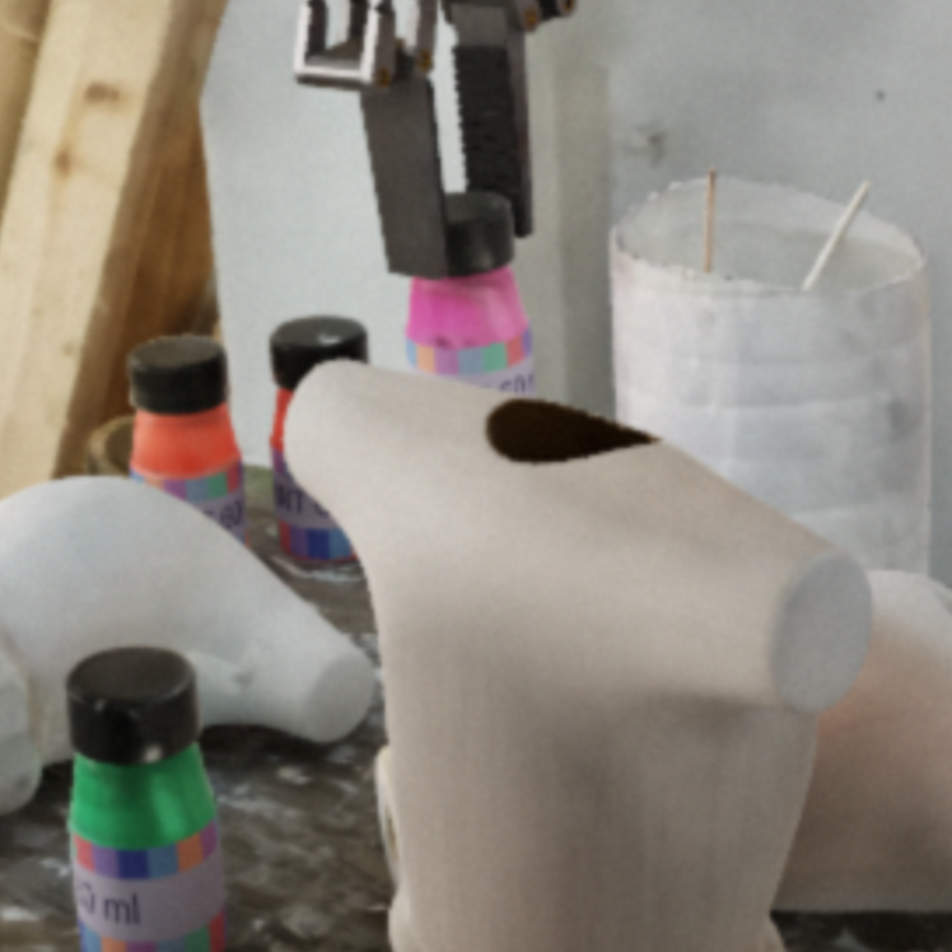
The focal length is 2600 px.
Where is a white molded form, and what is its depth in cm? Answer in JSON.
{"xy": [579, 708], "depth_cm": 52.8}
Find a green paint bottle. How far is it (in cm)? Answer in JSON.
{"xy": [173, 876], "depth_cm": 68.2}
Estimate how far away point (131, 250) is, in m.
1.210
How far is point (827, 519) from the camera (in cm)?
78.6
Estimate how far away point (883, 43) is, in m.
1.145
